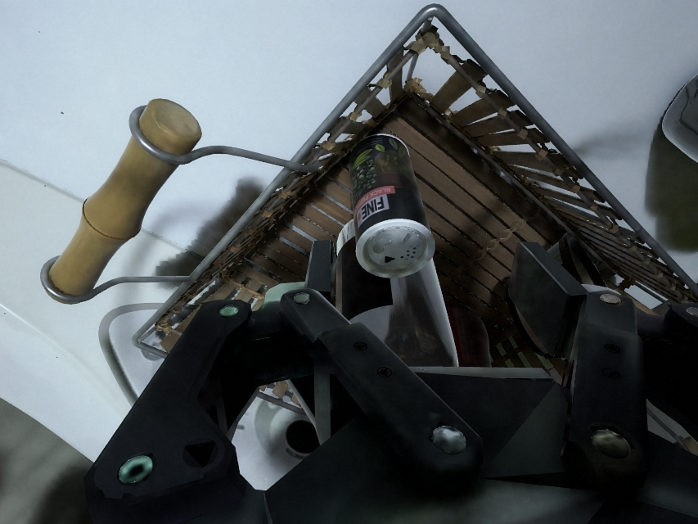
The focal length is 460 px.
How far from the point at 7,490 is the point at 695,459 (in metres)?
0.620

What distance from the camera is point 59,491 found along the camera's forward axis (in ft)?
1.659

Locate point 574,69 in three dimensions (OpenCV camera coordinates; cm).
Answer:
(13.7, -11.8, 28.7)

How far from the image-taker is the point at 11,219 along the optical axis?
11.63 inches

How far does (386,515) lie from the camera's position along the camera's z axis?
69 mm

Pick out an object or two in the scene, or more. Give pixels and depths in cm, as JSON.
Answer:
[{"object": "basket", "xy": [172, 127], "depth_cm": 14.5}, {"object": "pepper shaker", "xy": [375, 163], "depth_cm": 27.1}]

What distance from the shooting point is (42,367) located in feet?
0.999

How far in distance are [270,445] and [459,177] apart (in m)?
0.251

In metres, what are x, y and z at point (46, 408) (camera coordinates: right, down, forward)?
(-0.221, 0.106, 0.326)

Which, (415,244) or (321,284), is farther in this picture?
(415,244)

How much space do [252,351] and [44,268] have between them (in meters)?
0.132

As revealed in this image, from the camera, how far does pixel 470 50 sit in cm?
17.7

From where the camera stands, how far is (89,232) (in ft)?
0.558

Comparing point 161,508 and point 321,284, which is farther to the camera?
point 321,284

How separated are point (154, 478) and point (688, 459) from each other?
0.089 metres

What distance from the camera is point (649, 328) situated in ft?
0.390

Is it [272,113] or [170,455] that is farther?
[272,113]

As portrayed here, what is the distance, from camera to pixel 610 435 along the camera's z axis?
7.4 centimetres
